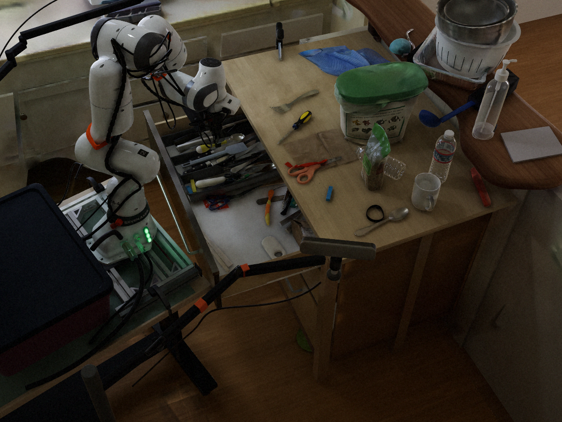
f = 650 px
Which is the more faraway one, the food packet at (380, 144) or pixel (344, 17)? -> Pixel (344, 17).
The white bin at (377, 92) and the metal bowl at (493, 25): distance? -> 0.41 metres.
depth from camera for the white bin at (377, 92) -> 2.08 metres.
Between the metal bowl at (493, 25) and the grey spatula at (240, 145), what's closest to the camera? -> The metal bowl.
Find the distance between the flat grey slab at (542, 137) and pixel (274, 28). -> 1.39 metres.
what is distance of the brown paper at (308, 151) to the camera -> 2.20 metres.
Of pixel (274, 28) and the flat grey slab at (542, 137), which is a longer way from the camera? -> Pixel (274, 28).
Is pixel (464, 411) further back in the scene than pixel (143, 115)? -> Nope.
